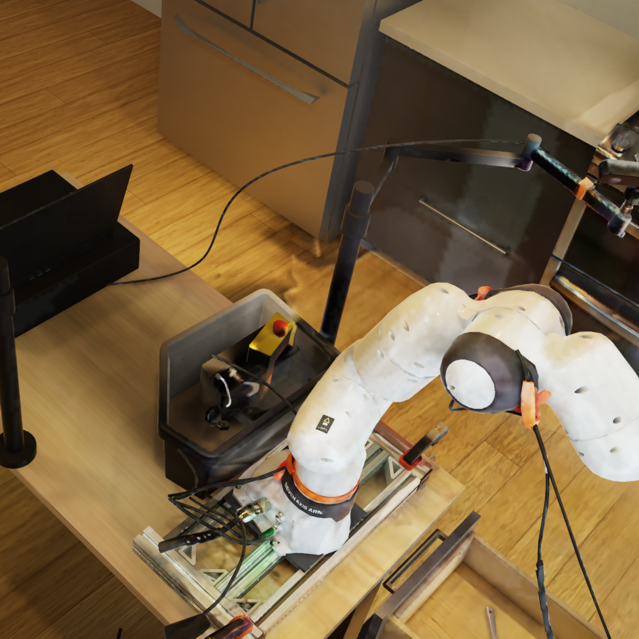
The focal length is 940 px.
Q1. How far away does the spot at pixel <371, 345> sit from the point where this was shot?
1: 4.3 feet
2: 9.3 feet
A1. 1

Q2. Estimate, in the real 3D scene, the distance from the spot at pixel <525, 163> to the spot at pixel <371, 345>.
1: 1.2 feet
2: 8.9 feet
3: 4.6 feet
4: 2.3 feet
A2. 4

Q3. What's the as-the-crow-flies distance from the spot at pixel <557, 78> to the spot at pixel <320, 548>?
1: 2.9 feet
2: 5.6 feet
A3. 2

